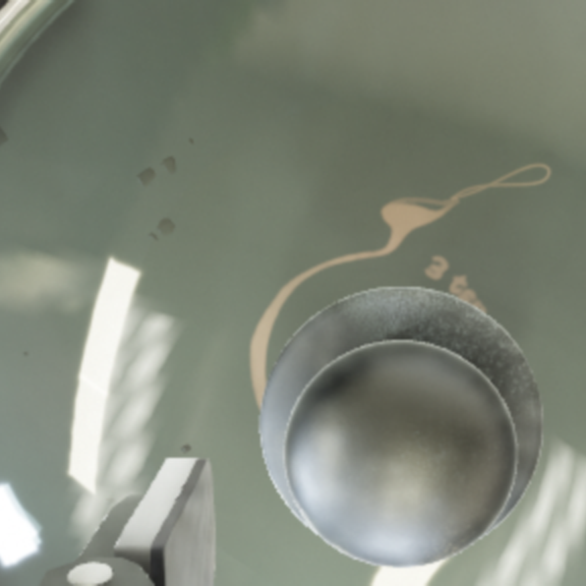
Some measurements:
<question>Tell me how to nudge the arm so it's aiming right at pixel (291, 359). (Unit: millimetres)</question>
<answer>25 millimeters to the left, 11 millimeters up</answer>
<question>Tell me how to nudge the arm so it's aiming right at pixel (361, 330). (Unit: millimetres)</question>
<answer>11 millimeters to the left, 17 millimeters up</answer>
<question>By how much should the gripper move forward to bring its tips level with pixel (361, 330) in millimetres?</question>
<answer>48 millimeters</answer>
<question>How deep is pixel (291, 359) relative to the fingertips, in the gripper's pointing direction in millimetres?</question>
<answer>49 millimeters</answer>
